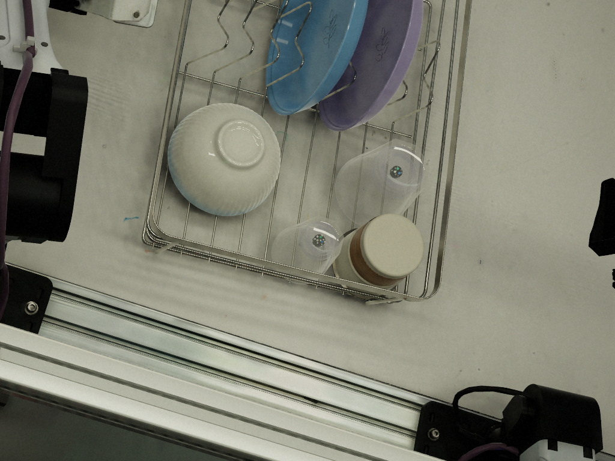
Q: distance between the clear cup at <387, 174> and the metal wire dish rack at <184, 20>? The distance is about 0.8 feet.
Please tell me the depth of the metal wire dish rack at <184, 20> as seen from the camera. Looks like 5.1 feet.
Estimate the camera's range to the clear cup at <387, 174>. It's about 5.2 feet away.
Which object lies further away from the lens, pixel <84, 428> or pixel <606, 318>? Pixel <606, 318>, by depth.
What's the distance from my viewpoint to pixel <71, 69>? Close to 5.3 feet.
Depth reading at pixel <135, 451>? The camera is 5.0 feet from pixel <135, 451>.
